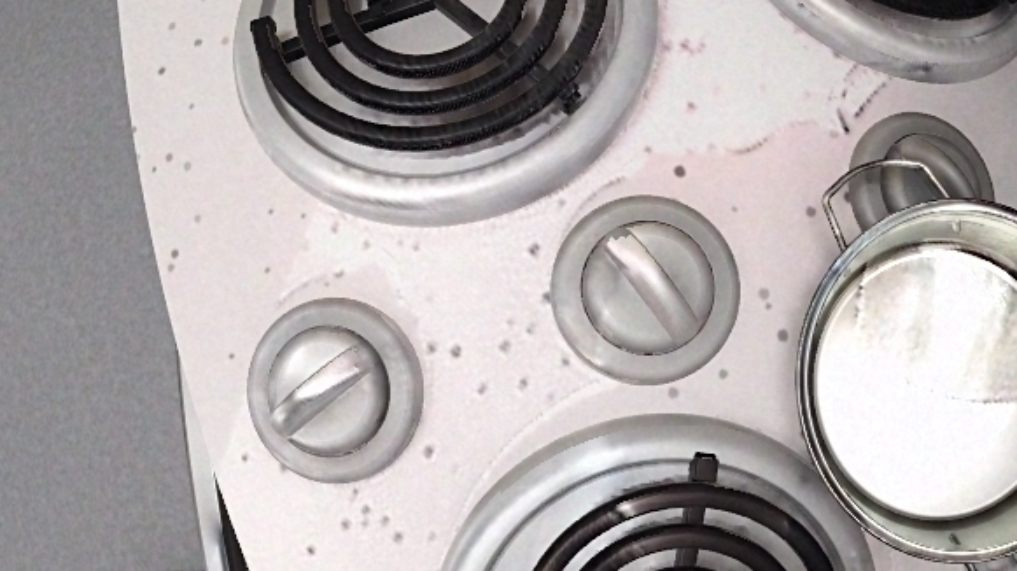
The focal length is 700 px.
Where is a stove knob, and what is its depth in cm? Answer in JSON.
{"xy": [305, 400], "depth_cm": 17.7}
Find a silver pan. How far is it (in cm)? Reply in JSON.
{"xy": [916, 412], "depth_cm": 18.8}
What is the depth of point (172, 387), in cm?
75.6
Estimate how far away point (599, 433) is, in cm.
19.0
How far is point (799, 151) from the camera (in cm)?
20.2
